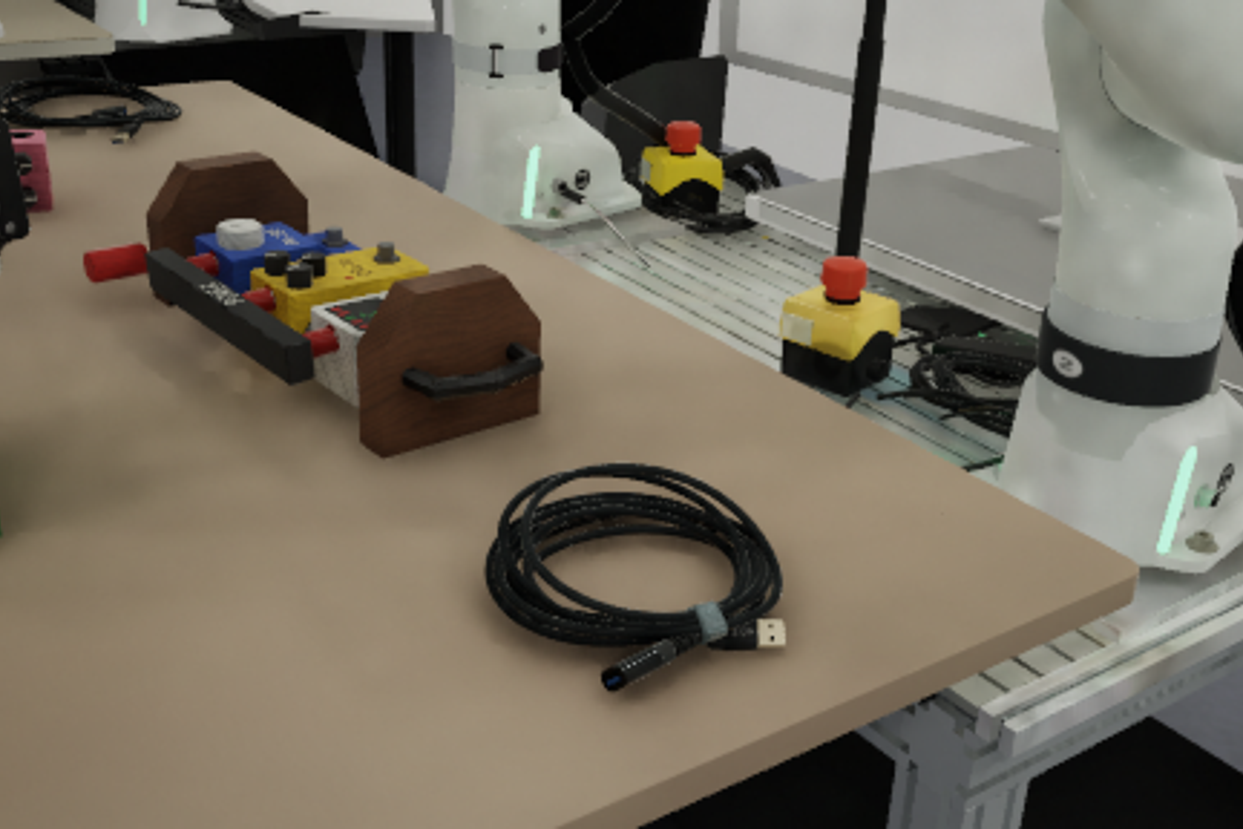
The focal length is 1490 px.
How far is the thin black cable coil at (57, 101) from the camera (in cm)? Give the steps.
Physical size ≈ 15.2 cm
Edges: (0, 91), (163, 120)
Size in the image = √((163 − 0)² + (120 − 91)²) = 166 px
Distance = focal length × physical size / size in the image = 1490 × 15.2 / 166 = 136.4 cm
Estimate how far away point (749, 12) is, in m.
1.983
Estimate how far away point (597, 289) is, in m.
1.070
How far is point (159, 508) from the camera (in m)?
0.743
